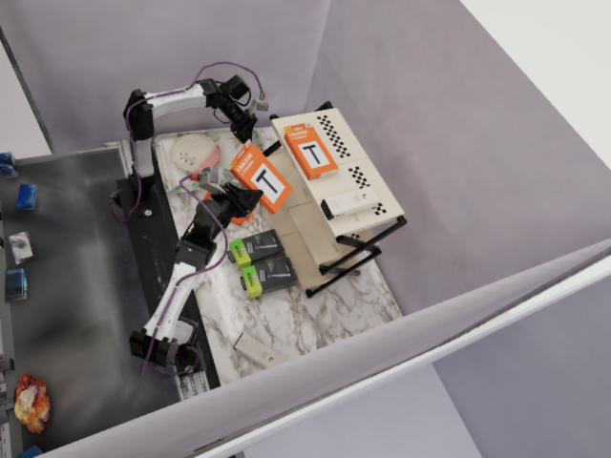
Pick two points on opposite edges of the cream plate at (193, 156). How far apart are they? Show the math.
True span ≈ 21.1 cm
Edge pixels: (169, 153), (221, 153)
Span in the image = 221 - 169 = 52 px
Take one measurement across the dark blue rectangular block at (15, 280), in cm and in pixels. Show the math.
True span ≈ 10.9 cm
Edge pixels: (15, 268), (15, 301)
Span in the image = 301 - 268 = 33 px
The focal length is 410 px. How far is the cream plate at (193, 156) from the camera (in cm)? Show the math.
Distance from the camera = focal length × true span / span in the image = 410 × 21.1 / 52 = 166.4 cm
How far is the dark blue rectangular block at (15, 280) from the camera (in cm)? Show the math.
Distance from the camera = focal length × true span / span in the image = 410 × 10.9 / 33 = 135.4 cm
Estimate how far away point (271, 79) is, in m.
1.731
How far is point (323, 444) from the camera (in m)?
1.285
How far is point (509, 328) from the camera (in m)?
1.123
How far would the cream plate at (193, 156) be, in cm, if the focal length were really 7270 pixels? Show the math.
Distance from the camera = focal length × true span / span in the image = 7270 × 21.1 / 52 = 2949.9 cm
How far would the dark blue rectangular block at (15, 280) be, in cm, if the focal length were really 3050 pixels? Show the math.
Distance from the camera = focal length × true span / span in the image = 3050 × 10.9 / 33 = 1007.4 cm
